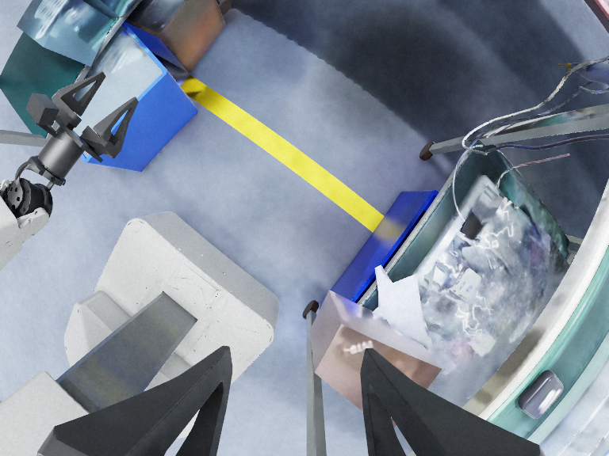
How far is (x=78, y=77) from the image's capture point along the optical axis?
477 mm

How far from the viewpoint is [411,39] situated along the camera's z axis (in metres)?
0.80

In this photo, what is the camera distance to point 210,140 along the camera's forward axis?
34.01 inches

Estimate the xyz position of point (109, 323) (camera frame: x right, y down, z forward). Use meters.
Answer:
(-0.523, 0.256, 0.619)

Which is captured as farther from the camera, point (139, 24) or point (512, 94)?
point (512, 94)

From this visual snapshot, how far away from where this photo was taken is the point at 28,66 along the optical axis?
0.46 meters

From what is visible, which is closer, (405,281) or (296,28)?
(405,281)

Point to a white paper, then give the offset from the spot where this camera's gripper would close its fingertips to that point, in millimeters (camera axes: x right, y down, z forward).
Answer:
(407, 298), offset (206, 87, 430)

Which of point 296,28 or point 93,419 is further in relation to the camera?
point 296,28

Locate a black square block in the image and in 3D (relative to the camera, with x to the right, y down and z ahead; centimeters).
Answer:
[473,223], at (35.2, -0.9, 53.2)

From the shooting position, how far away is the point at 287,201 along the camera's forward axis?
89.1 centimetres

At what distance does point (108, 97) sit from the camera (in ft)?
1.81

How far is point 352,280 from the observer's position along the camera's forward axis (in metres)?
0.75

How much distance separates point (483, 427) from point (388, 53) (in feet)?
3.34

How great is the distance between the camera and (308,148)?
866 millimetres

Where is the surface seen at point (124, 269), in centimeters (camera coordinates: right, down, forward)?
(-49.7, 11.5, 68.5)

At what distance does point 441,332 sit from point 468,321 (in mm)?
62

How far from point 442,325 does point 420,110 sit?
67.3 cm

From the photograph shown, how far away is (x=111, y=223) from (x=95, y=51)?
64.5 centimetres
